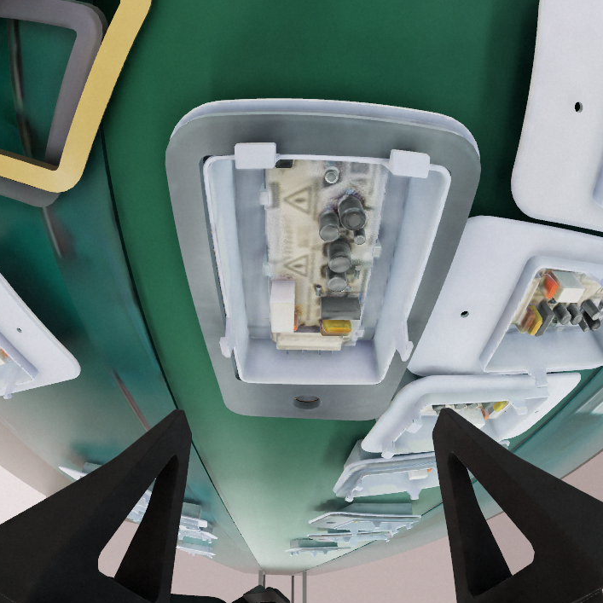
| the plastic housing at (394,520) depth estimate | 17 inches |
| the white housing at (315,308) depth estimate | 6 inches |
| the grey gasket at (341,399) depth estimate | 7 inches |
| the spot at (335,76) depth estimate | 4 inches |
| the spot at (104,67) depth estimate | 3 inches |
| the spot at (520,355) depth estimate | 7 inches |
